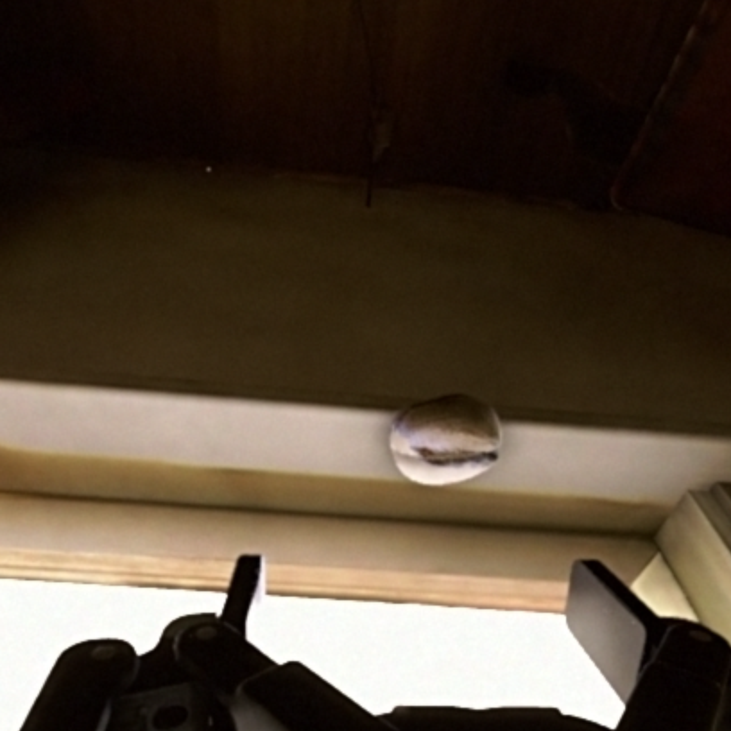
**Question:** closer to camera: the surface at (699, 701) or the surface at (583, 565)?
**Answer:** Should be the surface at (699, 701).

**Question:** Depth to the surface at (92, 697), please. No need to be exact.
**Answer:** Roughly 3 in.

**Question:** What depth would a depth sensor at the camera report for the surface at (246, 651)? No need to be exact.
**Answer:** Around 4 in.

